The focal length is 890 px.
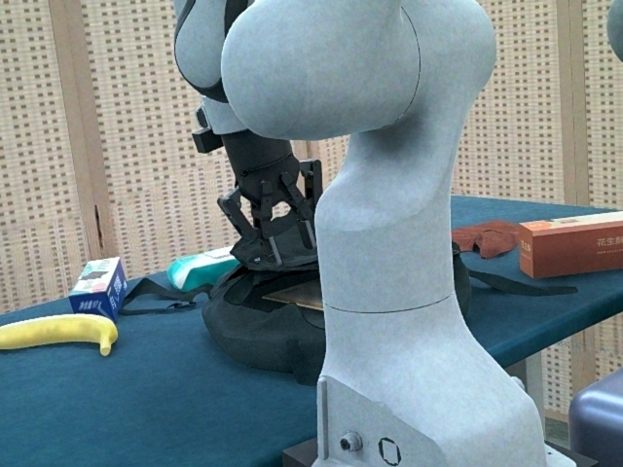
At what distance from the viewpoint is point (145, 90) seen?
1.942 metres

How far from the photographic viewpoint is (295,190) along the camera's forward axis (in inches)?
41.74

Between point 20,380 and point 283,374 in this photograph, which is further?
point 20,380

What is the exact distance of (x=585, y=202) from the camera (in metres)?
2.122

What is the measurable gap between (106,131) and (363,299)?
1356 mm

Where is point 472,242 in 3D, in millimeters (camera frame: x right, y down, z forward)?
(263, 15, 1461)

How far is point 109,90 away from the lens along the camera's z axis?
192.2 cm

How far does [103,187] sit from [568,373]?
1.239m

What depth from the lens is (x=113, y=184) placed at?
1.959 meters

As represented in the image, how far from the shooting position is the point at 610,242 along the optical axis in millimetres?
1251

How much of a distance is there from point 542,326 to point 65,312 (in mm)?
699

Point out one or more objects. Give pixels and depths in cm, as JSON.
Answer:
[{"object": "biscuit box", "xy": [556, 255], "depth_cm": 125.1}, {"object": "snack box", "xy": [109, 293], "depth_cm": 126.9}, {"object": "yellow banana", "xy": [40, 336], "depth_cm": 118.1}]

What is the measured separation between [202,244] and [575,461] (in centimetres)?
141.1

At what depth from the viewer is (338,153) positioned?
2156 millimetres

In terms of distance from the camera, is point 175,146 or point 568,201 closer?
point 175,146

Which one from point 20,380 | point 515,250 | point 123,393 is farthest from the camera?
point 515,250

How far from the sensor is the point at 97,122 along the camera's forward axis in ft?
6.312

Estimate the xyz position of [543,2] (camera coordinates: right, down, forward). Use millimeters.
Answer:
(544, -542, 2095)
